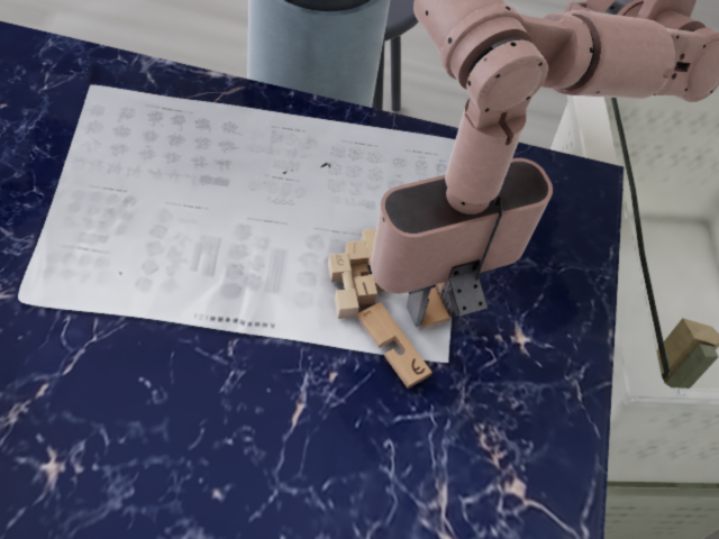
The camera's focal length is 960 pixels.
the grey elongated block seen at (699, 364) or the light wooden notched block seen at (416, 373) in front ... light wooden notched block
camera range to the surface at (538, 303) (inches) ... 39.1
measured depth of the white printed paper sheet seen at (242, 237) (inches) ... 39.2
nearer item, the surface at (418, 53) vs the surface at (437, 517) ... surface at (437, 517)
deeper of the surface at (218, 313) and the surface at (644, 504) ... surface at (644, 504)
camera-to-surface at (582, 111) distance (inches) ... 51.2
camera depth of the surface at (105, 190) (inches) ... 39.7
